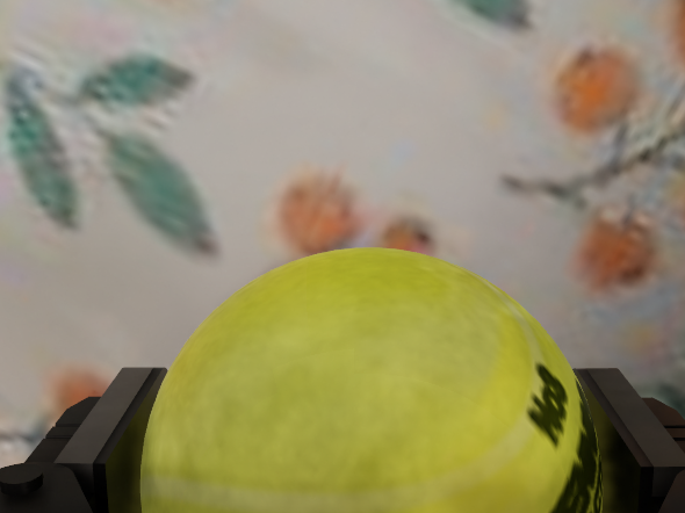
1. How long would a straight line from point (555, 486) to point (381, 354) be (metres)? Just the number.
0.027
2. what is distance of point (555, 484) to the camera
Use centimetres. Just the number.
11.2
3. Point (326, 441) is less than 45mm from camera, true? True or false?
false
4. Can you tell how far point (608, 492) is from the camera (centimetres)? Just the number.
12.6
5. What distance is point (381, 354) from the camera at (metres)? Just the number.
0.110
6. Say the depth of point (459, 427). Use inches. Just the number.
4.2
